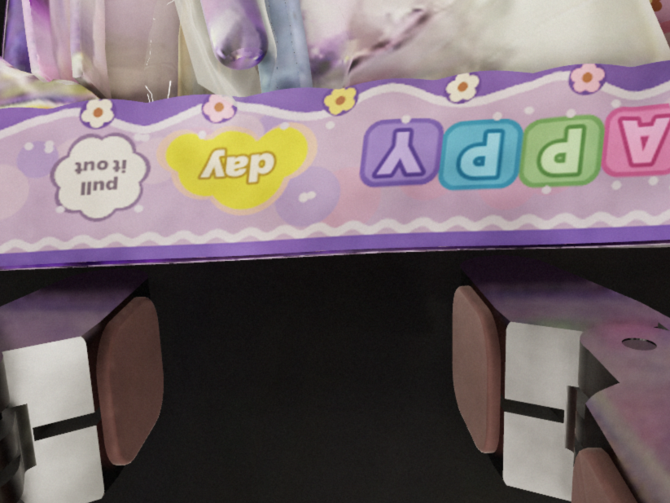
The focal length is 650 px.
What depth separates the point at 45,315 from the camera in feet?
0.423

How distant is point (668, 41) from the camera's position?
0.209 m

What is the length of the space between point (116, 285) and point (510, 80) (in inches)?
4.00

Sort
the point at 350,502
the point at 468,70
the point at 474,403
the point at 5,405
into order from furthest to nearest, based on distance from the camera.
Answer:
the point at 350,502, the point at 468,70, the point at 474,403, the point at 5,405

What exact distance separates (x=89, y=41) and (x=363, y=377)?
116 mm

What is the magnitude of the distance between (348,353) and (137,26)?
0.355 feet

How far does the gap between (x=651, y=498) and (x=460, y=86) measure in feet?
0.338

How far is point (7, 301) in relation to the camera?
201 millimetres

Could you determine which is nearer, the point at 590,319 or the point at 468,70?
the point at 590,319

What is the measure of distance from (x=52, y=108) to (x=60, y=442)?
76mm

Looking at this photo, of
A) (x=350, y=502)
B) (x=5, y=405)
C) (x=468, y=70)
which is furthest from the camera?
(x=350, y=502)

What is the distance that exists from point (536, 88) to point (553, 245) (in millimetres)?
37

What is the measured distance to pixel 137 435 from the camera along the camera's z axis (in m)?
0.137

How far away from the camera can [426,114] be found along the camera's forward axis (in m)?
0.148

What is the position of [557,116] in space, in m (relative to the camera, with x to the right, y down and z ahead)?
(0.051, -0.031, 0.147)

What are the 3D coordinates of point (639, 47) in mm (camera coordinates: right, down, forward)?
(74, -49, 156)

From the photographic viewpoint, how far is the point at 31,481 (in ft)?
0.389

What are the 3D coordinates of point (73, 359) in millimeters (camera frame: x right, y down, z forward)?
(-47, 19, 118)

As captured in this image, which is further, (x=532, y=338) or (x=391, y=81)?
(x=391, y=81)

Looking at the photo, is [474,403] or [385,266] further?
[385,266]

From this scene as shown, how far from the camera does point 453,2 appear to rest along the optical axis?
161 mm

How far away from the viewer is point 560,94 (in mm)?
147

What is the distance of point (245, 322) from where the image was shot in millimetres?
197
